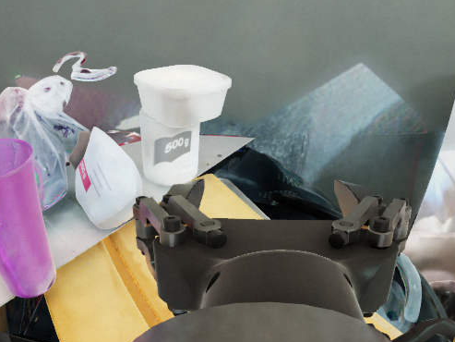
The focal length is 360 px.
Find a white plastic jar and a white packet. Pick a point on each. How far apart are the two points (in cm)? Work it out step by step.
White plastic jar: pixel (168, 109), depth ≈ 46.3 cm
White packet: pixel (97, 168), depth ≈ 39.5 cm
Difference across the image ≈ 10.3 cm
Depth difference = 46.3 - 39.5 = 6.8 cm
Distance = √(difference across the image² + depth difference²) = √(10.3² + 6.8²) = 12.3 cm
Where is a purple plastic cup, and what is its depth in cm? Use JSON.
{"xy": [14, 222], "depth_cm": 27.4}
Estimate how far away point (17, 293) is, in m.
0.308
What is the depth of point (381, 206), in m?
0.161
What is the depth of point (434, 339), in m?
0.508
